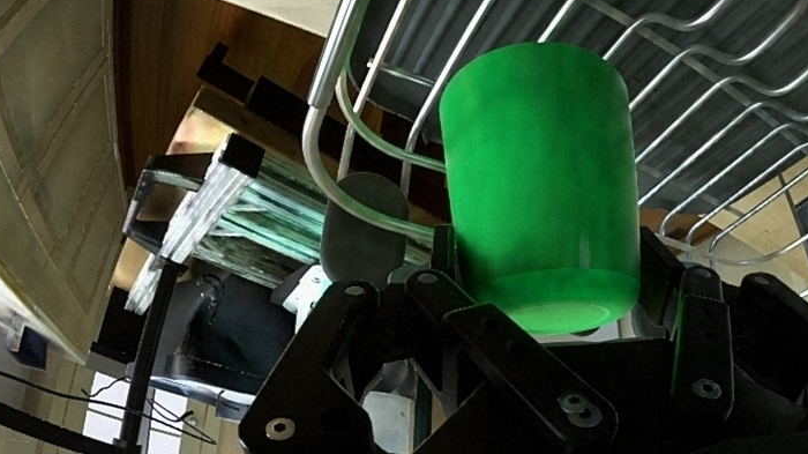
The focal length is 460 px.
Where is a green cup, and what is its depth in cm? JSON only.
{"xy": [558, 245], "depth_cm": 12.3}
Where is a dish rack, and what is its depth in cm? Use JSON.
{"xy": [356, 231], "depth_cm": 19.9}
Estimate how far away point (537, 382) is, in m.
0.07
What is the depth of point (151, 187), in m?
0.43
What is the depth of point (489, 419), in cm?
7.6
